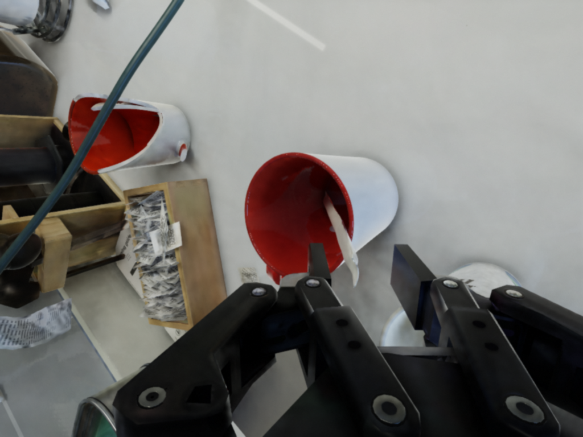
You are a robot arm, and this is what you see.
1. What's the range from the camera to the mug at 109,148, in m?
0.436 m
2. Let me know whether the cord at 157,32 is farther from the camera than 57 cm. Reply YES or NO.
NO
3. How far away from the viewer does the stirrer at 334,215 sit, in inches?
10.2 in
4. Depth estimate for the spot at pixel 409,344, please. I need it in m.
0.244 m
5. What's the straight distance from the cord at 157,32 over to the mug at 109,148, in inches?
6.7 in
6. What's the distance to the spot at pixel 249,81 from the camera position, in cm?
38.4 cm
